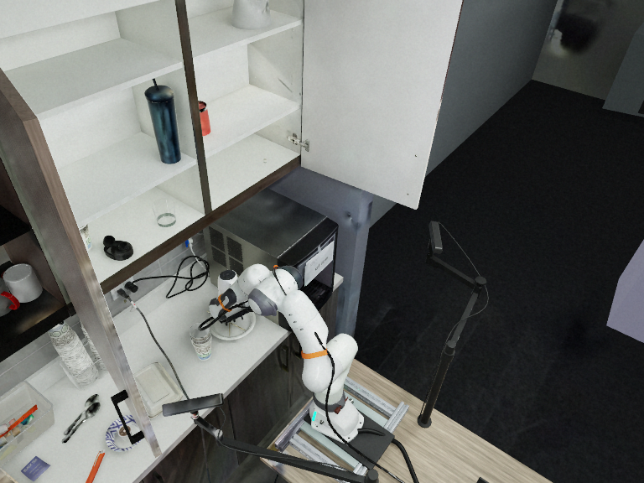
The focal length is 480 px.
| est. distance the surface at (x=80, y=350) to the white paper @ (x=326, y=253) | 1.09 m |
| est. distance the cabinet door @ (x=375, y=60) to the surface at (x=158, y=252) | 1.07 m |
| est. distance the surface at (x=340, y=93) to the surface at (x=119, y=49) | 0.83 m |
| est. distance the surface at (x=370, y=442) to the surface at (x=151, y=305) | 1.22 m |
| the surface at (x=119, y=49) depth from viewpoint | 1.56 m |
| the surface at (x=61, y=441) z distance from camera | 1.88 m |
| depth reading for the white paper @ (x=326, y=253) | 2.22 m |
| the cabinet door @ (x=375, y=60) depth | 1.81 m |
